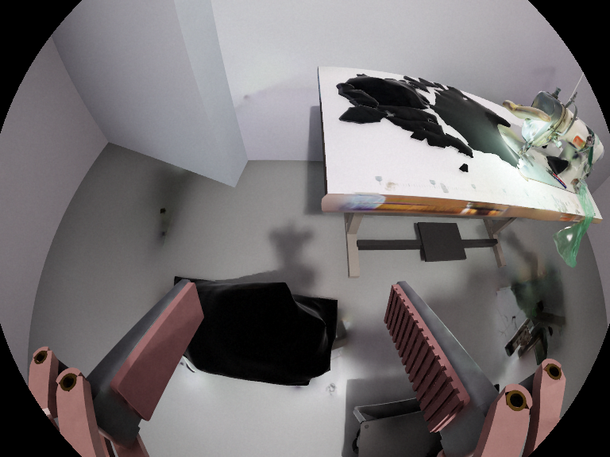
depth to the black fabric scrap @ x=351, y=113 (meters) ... 0.406
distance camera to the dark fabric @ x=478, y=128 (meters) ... 0.405
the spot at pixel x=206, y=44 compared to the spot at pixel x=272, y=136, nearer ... spot at pixel x=206, y=44
